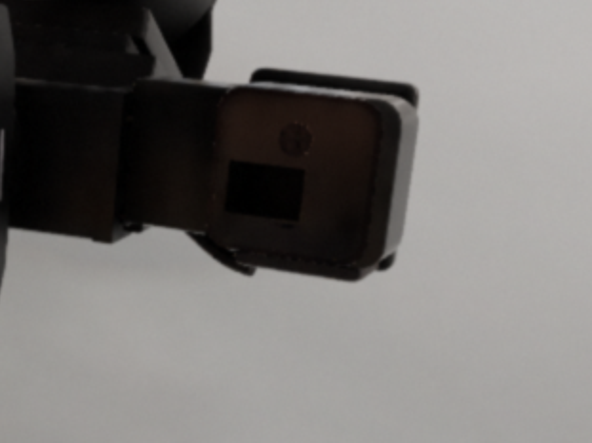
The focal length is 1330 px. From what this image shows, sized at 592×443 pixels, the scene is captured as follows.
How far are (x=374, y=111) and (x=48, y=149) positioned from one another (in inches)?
3.44

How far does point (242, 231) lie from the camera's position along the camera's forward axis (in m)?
0.34

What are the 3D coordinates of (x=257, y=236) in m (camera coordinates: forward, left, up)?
(0.337, 0.010, -0.004)

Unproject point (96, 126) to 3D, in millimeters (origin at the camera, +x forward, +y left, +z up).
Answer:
(346, 52, 25)

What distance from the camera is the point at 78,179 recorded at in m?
0.35

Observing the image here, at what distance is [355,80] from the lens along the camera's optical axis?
13.61 inches

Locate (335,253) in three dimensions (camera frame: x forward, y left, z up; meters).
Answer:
(0.332, -0.010, -0.008)

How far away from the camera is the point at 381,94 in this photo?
0.34 metres

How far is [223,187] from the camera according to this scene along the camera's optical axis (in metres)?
0.34

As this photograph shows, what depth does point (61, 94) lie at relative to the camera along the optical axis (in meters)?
0.35

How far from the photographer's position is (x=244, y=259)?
0.34 m

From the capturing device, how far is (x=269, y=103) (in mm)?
332

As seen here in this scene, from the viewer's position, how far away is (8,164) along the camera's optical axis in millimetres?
335
